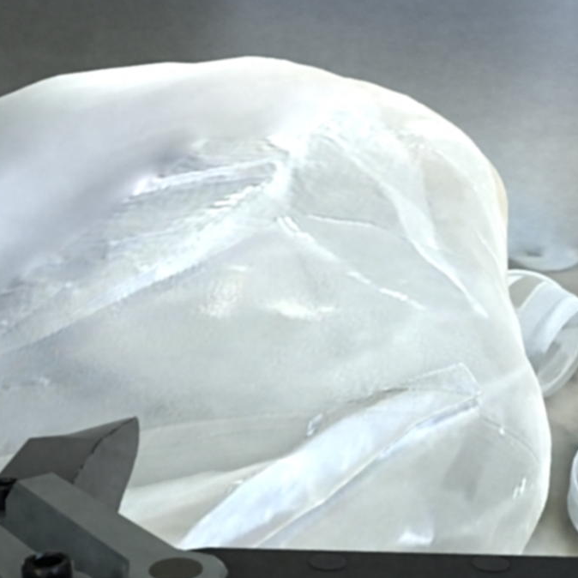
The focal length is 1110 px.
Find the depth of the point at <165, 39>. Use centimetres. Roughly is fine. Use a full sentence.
The distance between the lens and the point at <165, 39> is 97 centimetres.

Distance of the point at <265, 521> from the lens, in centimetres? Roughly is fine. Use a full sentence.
The estimated depth of the point at <265, 521> from the camera is 32 centimetres.

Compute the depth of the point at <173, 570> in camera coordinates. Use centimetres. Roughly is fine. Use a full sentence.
The point at <173, 570> has a depth from the camera of 12 centimetres.

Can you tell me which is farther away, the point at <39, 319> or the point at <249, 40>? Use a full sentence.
Comparing the point at <39, 319> with the point at <249, 40>, the object at greater depth is the point at <249, 40>.

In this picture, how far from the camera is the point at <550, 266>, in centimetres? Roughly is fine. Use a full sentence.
The point at <550, 266> appears at a camera distance of 73 centimetres.

